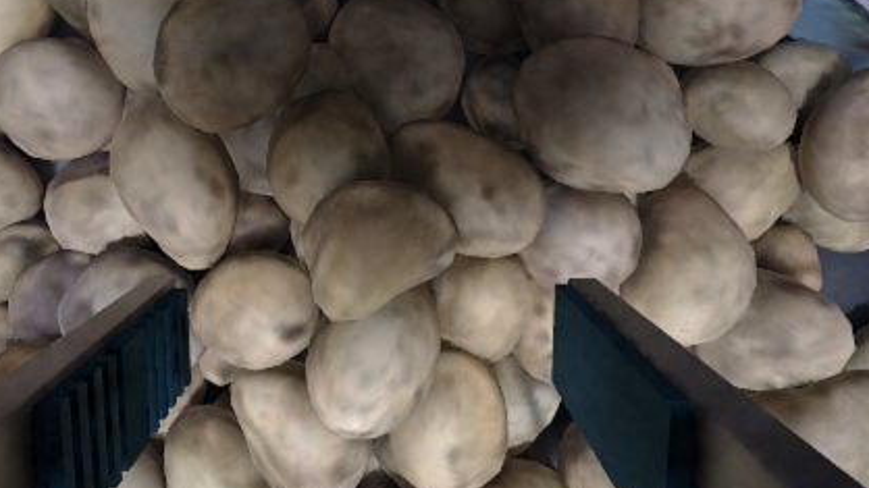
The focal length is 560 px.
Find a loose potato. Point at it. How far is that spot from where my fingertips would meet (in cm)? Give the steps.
Where the fingertips would meet: pixel (371, 333), depth: about 11.5 cm
Loose potato: pixel (366, 266), depth: about 14.9 cm
Ahead = object depth - fingertip depth = 14.9 - 11.5 = 3.4 cm
Right of the fingertips: about -0.2 cm
Down from the fingertips: about -0.7 cm
Straight-line distance = sqrt(ahead^2 + right^2 + down^2) = sqrt(3.4^2 + (-0.2)^2 + (-0.7)^2) = 3.5 cm
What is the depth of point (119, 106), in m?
0.21
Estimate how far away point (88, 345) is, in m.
0.08
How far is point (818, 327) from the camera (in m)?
0.19
